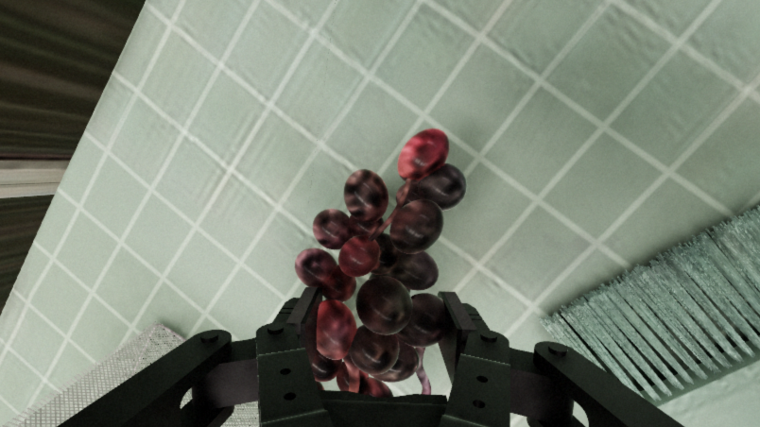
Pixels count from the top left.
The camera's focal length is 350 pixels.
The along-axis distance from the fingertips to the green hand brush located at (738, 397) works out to 0.020 meters.
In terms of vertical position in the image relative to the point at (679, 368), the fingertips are further up.
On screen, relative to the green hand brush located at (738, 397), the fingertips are higher.
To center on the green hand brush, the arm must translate right.
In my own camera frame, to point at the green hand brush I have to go down.
